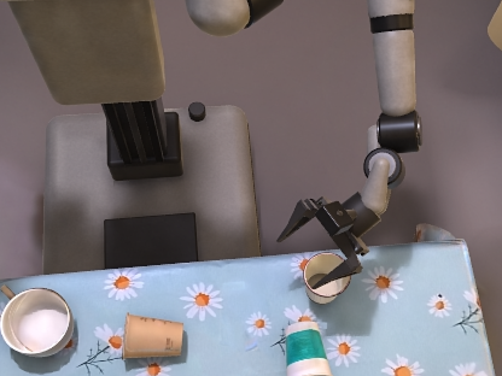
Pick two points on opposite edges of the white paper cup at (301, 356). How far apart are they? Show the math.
Actual span ≈ 6.4 cm
Opposite edges: (285, 356), (325, 356)
Span in the image = 325 − 285 = 40 px
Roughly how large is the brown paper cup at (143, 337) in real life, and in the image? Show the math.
Actual span ≈ 9.1 cm
Opposite edges: (123, 336), (182, 341)
Span in the image = √((182 − 123)² + (341 − 336)²) = 59 px
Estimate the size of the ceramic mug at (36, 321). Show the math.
Actual span ≈ 10.8 cm
Opposite edges: (0, 321), (73, 321)
Span in the image = 73 − 0 = 73 px
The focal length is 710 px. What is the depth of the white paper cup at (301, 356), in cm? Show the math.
Depth = focal length × actual span ÷ span in the image = 710 × 6.4 ÷ 40 = 113.6 cm
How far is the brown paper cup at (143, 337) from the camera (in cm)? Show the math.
Depth = focal length × actual span ÷ span in the image = 710 × 9.1 ÷ 59 = 109.5 cm
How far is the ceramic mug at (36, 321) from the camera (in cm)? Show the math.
Depth = focal length × actual span ÷ span in the image = 710 × 10.8 ÷ 73 = 105.0 cm
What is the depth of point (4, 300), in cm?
117.1
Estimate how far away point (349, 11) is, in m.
2.087
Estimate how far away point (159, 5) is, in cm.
203.3
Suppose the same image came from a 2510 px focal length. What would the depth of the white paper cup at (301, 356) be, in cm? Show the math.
Depth = focal length × actual span ÷ span in the image = 2510 × 6.4 ÷ 40 = 401.6 cm
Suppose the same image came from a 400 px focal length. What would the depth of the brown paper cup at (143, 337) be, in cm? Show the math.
Depth = focal length × actual span ÷ span in the image = 400 × 9.1 ÷ 59 = 61.7 cm
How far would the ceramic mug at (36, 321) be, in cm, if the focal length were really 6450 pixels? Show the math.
Depth = focal length × actual span ÷ span in the image = 6450 × 10.8 ÷ 73 = 954.2 cm
